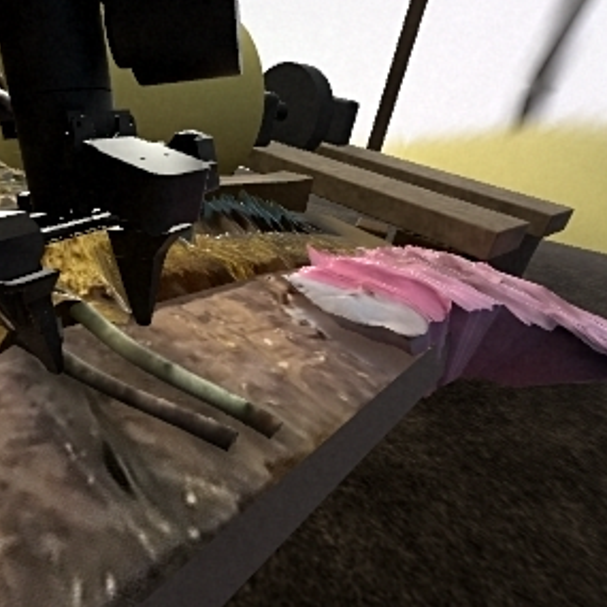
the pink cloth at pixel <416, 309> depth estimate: 16.9 in
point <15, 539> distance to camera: 7.3 in
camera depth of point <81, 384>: 11.1 in
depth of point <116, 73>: 26.0 in
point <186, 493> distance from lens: 9.4 in
